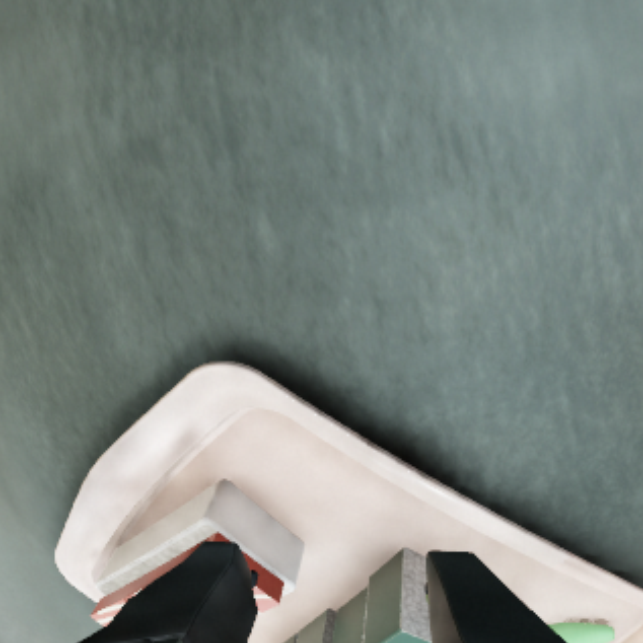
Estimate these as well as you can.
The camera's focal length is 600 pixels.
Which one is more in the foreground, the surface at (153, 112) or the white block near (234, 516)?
the surface at (153, 112)
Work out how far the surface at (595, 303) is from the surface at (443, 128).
about 65 millimetres
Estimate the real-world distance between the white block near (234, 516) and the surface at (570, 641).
about 134 millimetres
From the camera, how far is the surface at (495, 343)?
about 163 millimetres
